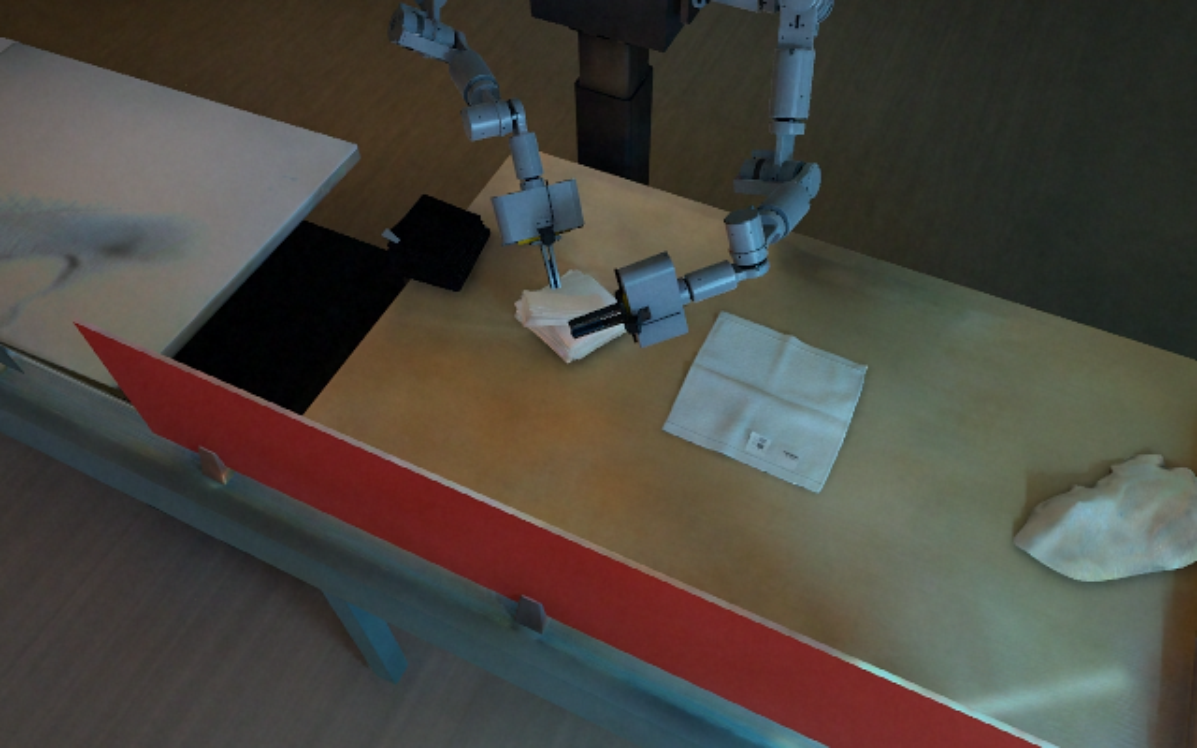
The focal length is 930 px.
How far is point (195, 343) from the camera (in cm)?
190.5
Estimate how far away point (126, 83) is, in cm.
226.0
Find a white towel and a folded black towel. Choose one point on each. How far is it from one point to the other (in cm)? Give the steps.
White towel: at (808, 397), depth ≈ 170.8 cm
Folded black towel: at (432, 227), depth ≈ 183.9 cm
Offset in the image plane ≈ 79.0 cm
Depth offset = 183.9 - 170.8 = 13.1 cm
Total distance = √(offset in the image plane² + depth offset²) = √(79.0² + 13.1²) = 80.1 cm
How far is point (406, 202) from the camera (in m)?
3.085
